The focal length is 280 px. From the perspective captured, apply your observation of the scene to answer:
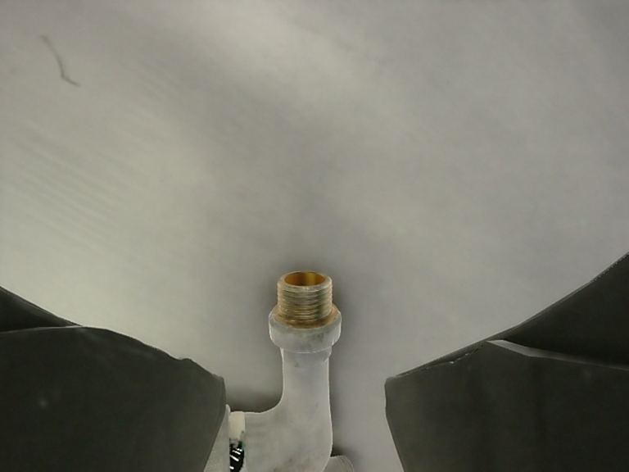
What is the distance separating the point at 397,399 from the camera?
2.83 inches

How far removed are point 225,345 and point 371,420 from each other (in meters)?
0.08

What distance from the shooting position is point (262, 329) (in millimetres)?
123

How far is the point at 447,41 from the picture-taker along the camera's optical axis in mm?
110

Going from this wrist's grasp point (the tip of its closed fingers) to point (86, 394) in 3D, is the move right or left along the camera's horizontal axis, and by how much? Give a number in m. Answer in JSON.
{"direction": "left", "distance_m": 0.025}

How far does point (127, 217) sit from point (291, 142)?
2.74 inches

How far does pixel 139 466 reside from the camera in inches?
1.77

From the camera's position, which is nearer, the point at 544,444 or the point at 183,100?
the point at 544,444

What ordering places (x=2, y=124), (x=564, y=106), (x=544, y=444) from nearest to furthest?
1. (x=544, y=444)
2. (x=2, y=124)
3. (x=564, y=106)

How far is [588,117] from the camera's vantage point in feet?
0.40

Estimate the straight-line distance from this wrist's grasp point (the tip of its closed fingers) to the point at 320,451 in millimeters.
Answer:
53

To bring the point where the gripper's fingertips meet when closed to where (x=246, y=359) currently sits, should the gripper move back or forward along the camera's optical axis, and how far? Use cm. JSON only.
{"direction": "forward", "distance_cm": 4.1}

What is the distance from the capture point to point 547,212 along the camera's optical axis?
0.418 feet

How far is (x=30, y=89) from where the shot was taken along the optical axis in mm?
98

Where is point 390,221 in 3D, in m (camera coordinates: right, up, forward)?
(0.032, 0.006, 0.120)

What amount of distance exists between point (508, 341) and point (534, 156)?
0.396 ft

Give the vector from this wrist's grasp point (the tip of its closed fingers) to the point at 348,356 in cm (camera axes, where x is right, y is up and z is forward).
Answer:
(1.8, -1.7, 4.6)

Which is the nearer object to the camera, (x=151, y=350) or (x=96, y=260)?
(x=151, y=350)

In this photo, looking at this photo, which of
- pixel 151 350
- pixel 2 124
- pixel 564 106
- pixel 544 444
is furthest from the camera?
pixel 564 106

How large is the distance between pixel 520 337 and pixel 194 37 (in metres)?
0.13

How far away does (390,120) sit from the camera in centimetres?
11.3

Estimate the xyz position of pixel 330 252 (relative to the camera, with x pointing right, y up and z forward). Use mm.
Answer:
(7, -7, 120)

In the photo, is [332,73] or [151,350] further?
[332,73]

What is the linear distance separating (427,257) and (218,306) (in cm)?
9.3

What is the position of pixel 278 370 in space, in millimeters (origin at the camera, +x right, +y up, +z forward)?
(-16, -60, 127)

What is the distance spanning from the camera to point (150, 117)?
0.10 m

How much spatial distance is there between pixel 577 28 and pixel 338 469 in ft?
0.69
